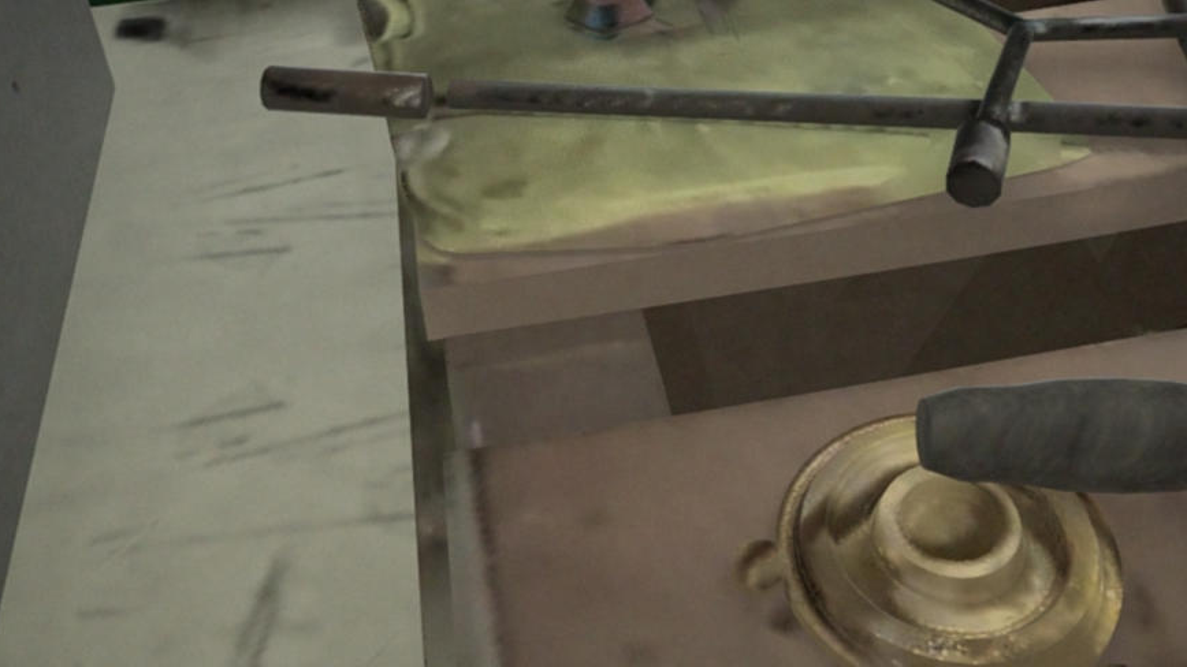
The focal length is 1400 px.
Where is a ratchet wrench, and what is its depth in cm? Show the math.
Pixel: (1079, 442)
Edges: (1111, 377), (1111, 493)
Size in pixels = 493 - 377 = 116 px
Physical size ≈ 2.5 cm
Depth = focal length × physical size / size in pixels = 1400 × 2.5 / 116 = 30.2 cm
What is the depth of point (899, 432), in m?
0.336
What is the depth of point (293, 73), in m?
0.463
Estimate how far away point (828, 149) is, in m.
0.435
